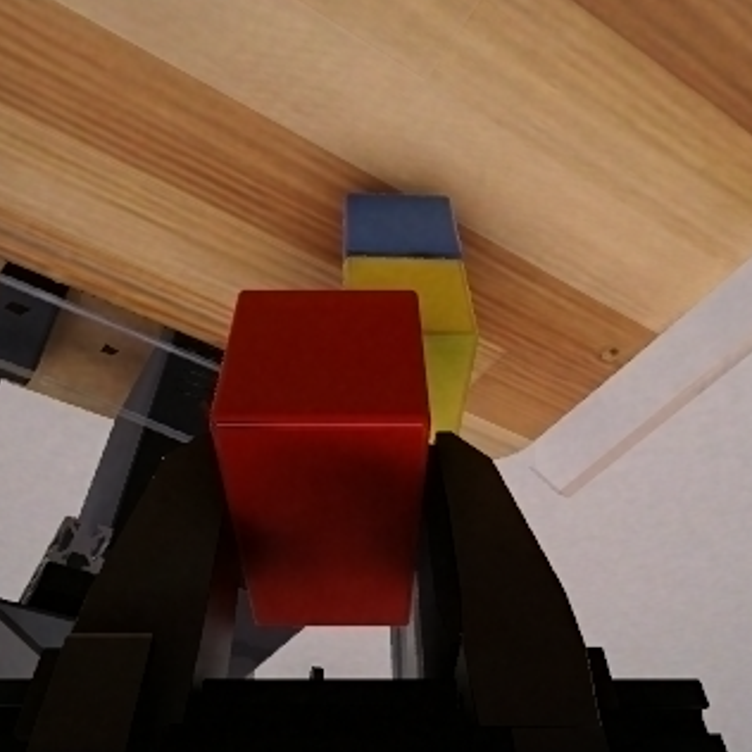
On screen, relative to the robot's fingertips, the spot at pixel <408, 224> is higher.
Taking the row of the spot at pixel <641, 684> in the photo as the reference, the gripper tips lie above it.
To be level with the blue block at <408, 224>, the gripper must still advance 6.6 centimeters.
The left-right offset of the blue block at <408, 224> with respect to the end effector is 1.8 centimeters right.
